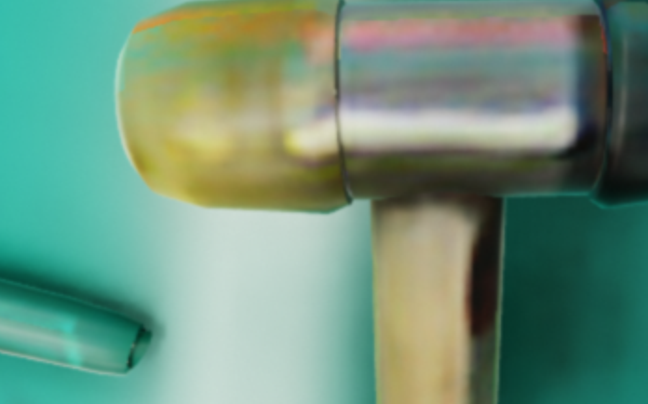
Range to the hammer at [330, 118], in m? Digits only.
0.083
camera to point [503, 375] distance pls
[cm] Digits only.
13.8
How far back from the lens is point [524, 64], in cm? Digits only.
8.1
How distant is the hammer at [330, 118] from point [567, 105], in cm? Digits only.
2.4
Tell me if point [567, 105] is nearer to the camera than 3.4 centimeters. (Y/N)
N.
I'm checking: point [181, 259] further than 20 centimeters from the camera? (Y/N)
N.
